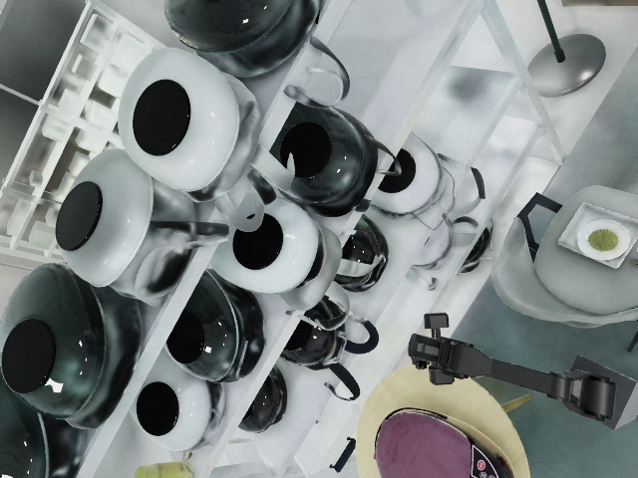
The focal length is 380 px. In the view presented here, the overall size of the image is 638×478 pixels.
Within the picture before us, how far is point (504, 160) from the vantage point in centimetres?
179.5

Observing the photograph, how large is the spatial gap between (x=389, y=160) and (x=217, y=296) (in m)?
0.722

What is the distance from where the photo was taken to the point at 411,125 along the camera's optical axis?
1.225 metres

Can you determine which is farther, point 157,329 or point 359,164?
point 359,164

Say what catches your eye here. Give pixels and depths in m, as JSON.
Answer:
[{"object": "white rounded container", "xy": [414, 160], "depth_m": 1.428}, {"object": "black rounded container", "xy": [302, 344], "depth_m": 1.546}, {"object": "pale rounded container", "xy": [140, 213], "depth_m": 0.892}, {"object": "chair", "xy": [534, 280], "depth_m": 1.457}]

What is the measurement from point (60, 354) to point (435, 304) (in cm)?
150.6

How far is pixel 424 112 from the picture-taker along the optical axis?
1707mm

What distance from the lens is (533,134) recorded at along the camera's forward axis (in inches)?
68.50

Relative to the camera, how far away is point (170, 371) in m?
1.325

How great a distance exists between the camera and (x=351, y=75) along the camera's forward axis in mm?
1444

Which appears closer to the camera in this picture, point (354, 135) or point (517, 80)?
point (354, 135)

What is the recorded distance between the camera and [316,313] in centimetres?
157.6

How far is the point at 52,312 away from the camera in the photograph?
0.941 meters

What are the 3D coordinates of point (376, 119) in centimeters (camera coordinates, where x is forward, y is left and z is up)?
(128.7, -19.4, 40.3)

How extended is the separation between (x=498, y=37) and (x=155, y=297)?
137.2 cm

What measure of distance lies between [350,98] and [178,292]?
0.919 m

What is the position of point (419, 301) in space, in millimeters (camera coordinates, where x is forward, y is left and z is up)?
(1876, -494, -307)

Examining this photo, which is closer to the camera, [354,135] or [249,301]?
[354,135]
